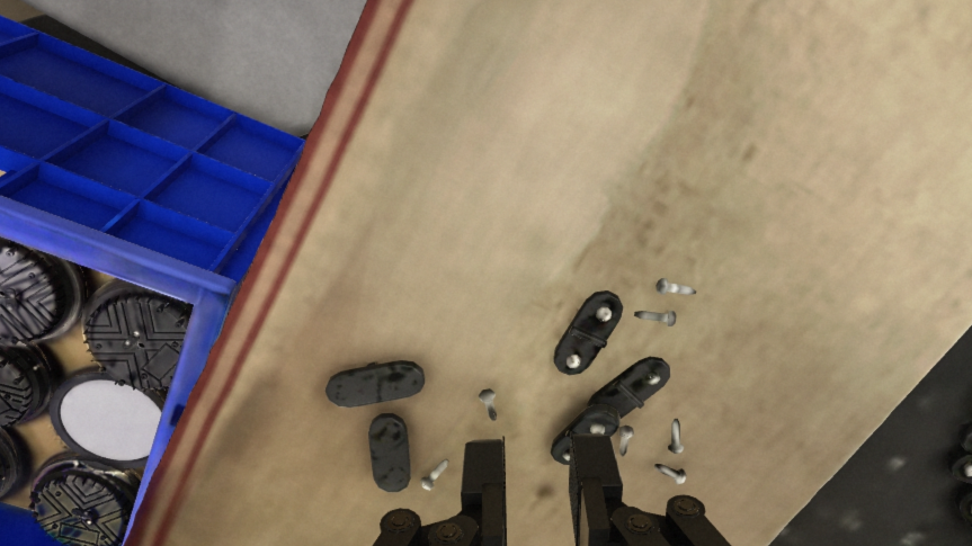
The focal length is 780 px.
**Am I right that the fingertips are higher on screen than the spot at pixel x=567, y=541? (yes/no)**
Yes.

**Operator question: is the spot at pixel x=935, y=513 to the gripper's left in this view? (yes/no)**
No

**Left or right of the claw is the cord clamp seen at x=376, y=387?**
My answer: left.

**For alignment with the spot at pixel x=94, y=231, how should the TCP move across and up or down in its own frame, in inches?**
Go 10.7 inches to the left and 3.4 inches down.

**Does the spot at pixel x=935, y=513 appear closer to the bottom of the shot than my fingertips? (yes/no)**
Yes.

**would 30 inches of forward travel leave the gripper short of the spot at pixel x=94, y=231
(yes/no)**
No

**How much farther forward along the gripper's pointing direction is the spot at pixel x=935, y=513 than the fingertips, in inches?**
Roughly 1.0 inches.

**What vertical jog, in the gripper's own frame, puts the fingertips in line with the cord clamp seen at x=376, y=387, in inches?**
About 0.3 inches up.

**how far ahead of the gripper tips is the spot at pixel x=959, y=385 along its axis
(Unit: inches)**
The spot at pixel x=959, y=385: 1.0 inches.

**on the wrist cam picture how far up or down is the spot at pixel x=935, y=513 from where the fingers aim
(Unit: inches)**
That's 1.8 inches down, gripper frame.

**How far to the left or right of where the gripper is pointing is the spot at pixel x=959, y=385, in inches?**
4.4 inches to the right, more or less.

